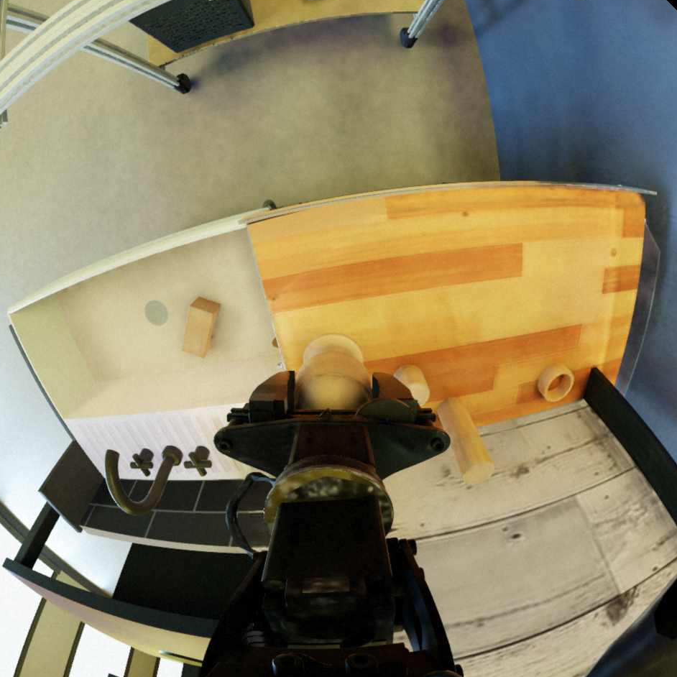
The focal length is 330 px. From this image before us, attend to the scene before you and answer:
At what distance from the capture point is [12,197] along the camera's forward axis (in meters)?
0.627

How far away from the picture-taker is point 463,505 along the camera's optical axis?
0.839ft

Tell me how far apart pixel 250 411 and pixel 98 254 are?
92.5 centimetres

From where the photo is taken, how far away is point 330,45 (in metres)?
0.547

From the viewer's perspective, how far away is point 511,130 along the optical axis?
0.566 m

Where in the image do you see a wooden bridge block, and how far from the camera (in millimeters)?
(203, 312), 336 millimeters

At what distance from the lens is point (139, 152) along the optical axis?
637 millimetres

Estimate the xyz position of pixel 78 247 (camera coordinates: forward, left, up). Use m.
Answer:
(0.734, 0.758, 0.271)

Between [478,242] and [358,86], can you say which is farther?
[358,86]

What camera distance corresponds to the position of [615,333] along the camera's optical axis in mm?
288

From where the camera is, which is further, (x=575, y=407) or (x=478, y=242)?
(x=575, y=407)

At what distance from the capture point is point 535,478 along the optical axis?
0.847 ft

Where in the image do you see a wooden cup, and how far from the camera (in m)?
(326, 361), 0.185 m

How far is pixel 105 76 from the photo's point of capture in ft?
1.703

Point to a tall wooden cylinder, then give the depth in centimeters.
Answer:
[475, 469], 24.0 centimeters

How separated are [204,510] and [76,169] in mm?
932

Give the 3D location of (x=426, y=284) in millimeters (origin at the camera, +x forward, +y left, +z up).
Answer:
(263, -72, 45)

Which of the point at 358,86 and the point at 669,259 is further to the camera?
the point at 358,86

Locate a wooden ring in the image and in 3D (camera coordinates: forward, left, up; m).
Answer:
[555, 395], at (0.308, -0.241, -0.062)

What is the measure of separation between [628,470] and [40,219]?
1383 mm

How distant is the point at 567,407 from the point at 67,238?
3.959 feet
